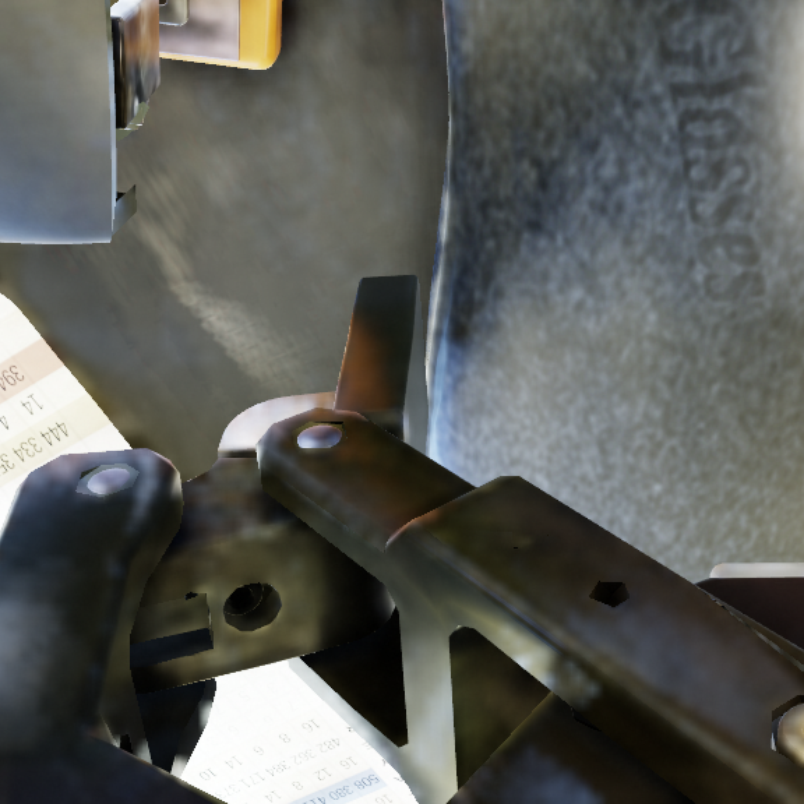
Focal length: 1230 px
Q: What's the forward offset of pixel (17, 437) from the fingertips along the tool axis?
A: 2.8 cm
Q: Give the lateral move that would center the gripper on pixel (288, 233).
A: left 6.7 cm
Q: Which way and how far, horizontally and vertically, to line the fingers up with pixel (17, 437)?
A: left 11.7 cm, then down 4.0 cm
